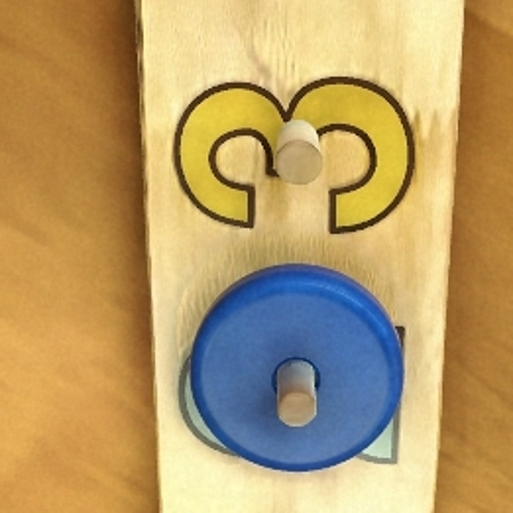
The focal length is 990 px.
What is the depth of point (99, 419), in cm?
20.1
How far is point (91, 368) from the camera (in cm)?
19.7
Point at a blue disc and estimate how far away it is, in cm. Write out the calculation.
Position in the image: (370, 382)
Opposite edges: (189, 367), (404, 367)
Span in the image = 404 − 189 = 215 px
Physical span ≈ 3.8 cm
Distance = focal length × physical span / span in the image = 990 × 3.8 / 215 = 17.5 cm
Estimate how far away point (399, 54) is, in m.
0.165
